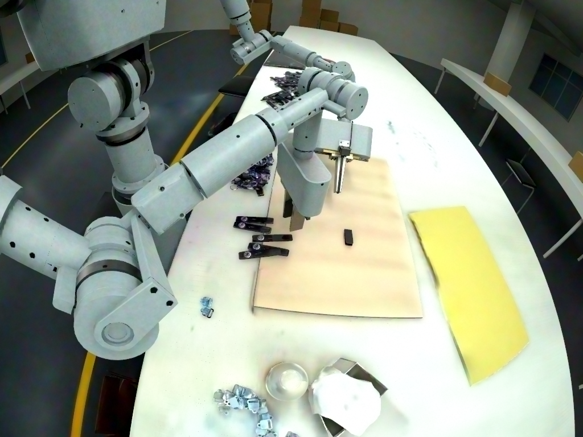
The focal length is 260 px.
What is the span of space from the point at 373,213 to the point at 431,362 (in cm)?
41.4

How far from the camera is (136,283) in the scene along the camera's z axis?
15.8 centimetres

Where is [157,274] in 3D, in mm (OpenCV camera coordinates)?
(-96, 40, 164)

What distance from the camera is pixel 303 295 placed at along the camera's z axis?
0.510m

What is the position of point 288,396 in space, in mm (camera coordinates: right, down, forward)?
(-5, 259, 311)

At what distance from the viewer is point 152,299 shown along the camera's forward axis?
145mm

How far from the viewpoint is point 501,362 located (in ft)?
1.342

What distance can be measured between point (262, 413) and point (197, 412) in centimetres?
11.5

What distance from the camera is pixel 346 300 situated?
0.511 meters

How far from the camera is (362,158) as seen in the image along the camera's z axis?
65.8cm

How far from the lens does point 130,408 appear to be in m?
0.736

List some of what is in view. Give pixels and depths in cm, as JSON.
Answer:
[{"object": "small open box", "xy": [341, 392], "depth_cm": 33.1}, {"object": "yellow rectangular sheet", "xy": [472, 299], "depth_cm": 51.5}, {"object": "black strap", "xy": [270, 252], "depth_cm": 55.9}]

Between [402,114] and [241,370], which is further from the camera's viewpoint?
[402,114]

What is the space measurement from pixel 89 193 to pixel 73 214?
0.752 ft

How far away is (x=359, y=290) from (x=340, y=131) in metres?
0.394

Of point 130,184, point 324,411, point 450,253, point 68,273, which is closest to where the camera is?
point 68,273

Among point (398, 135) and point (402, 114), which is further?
point (402, 114)

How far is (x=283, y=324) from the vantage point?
473 mm
